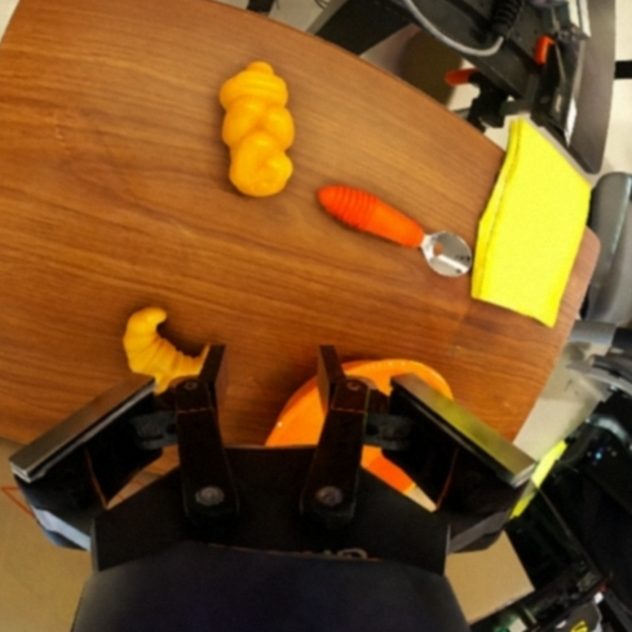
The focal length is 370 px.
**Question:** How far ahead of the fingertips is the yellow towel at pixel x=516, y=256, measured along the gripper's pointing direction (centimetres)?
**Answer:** About 11.3 centimetres.

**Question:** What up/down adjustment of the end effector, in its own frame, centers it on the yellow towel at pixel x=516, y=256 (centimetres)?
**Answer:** Move the gripper 3.8 centimetres up.

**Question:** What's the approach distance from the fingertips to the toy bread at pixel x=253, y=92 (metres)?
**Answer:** The toy bread at pixel x=253, y=92 is 0.044 metres ahead.

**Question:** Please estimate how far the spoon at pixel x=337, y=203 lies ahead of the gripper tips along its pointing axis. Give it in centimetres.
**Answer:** Estimated 7.1 centimetres.

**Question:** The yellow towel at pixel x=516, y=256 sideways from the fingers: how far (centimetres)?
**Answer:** About 20.9 centimetres to the right.

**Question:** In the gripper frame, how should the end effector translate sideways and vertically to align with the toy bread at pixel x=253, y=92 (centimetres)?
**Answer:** To line the gripper up with the toy bread at pixel x=253, y=92 in its own frame, it should move 1.0 centimetres to the left and 13.4 centimetres up.

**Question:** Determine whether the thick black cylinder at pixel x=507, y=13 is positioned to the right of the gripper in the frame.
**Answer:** yes

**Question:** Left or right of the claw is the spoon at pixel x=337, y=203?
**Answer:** I'm going with right.

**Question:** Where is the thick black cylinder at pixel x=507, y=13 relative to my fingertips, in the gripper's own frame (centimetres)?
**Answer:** It's 20.5 centimetres to the right, 26.2 centimetres up and 11.5 centimetres forward in the gripper's frame.

